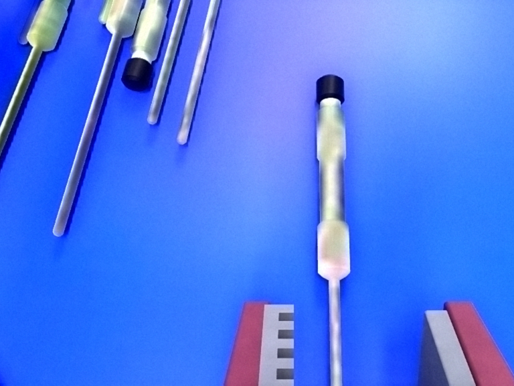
<question>I want to know the distance between the gripper fingertips and the stepped rod at (339, 267).
Options: 0.058 m | 0.028 m</question>
<answer>0.028 m</answer>
<question>Looking at the image, is the point at (57, 118) situated on the gripper's left or right?
Options: left | right</question>
<answer>left</answer>
<question>Does the direction the gripper faces take it within 0.02 m of the point at (315, 309)?
Options: Yes | No</question>
<answer>Yes</answer>
